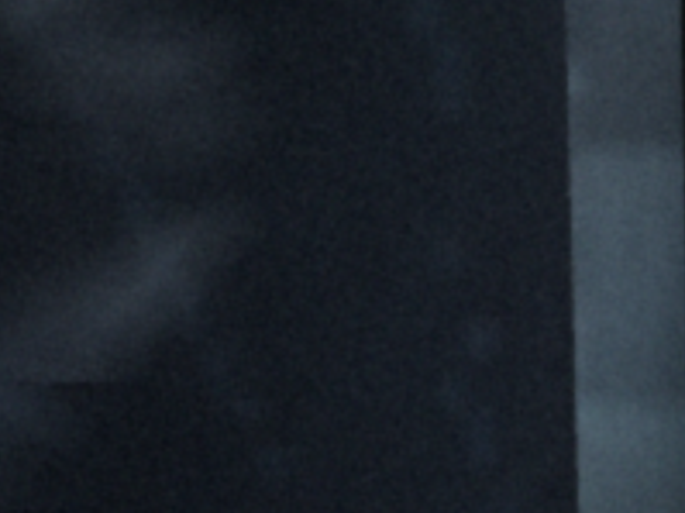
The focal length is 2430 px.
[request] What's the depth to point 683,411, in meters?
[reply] The depth is 0.200 m.
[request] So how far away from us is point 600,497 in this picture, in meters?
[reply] Its depth is about 0.204 m.
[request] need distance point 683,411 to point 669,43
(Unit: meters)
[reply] Around 0.030 m, point to point.
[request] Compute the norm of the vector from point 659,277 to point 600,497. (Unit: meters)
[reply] Around 0.019 m, point to point.
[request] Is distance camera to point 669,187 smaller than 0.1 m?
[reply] No
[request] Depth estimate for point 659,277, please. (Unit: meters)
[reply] 0.200 m or so.
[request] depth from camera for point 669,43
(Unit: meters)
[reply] I'd say 0.199 m.
